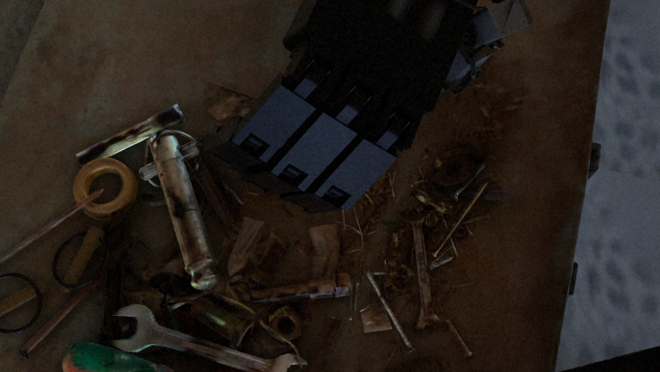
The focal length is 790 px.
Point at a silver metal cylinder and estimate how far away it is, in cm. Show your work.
Location: (203, 271)
Edges: (165, 129), (186, 272)
Apparent span = sqrt((186 - 165)^2 + (272 - 129)^2) = 145 px
Real span ≈ 12.1 cm
Depth = focal length * real span / apparent span = 790 * 12.1 / 145 = 65.9 cm
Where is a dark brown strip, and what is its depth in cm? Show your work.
Location: (221, 202)
Edges: (197, 167), (233, 225)
Apparent span = sqrt((233 - 197)^2 + (225 - 167)^2) = 68 px
Real span ≈ 5.9 cm
Depth = focal length * real span / apparent span = 790 * 5.9 / 68 = 68.5 cm
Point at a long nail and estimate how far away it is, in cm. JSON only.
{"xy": [25, 351], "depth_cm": 62.1}
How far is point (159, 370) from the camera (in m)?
0.62
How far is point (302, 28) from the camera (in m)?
0.51
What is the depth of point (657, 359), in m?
1.57
